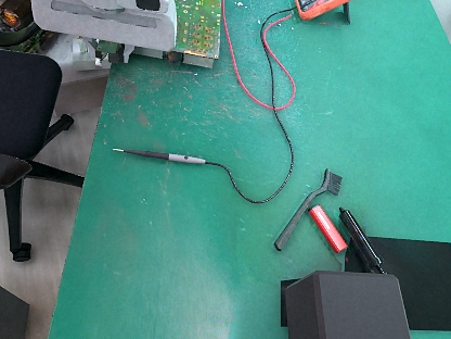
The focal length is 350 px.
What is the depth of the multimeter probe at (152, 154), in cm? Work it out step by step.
Real size ≈ 13.0 cm
Edge pixels: (116, 150), (204, 161)
Size in pixels = √((204 - 116)² + (161 - 150)²) = 89 px
Depth = focal length × real size / size in pixels = 350 × 13.0 / 89 = 51.1 cm
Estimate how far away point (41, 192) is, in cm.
122.4
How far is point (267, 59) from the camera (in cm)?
68.3
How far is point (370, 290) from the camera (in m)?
0.38
